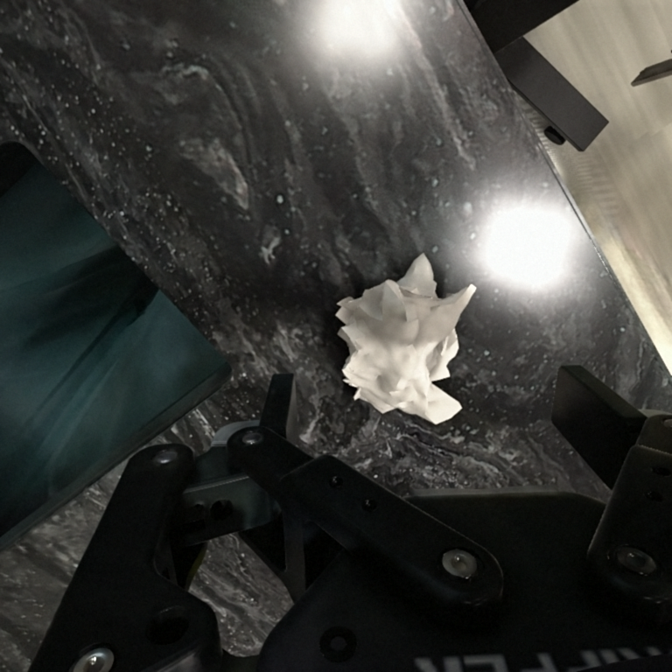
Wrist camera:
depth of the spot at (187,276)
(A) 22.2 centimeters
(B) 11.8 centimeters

(A) 22.2 centimeters

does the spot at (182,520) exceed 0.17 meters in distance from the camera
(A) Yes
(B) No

(B) No

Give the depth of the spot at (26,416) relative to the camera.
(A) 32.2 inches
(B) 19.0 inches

(B) 19.0 inches

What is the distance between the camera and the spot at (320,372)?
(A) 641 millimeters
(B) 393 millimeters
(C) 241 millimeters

(C) 241 millimeters

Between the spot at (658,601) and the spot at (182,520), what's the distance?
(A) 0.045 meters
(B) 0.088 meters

(B) 0.088 meters

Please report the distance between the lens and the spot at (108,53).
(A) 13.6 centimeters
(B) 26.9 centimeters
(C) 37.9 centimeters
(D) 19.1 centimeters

(D) 19.1 centimeters

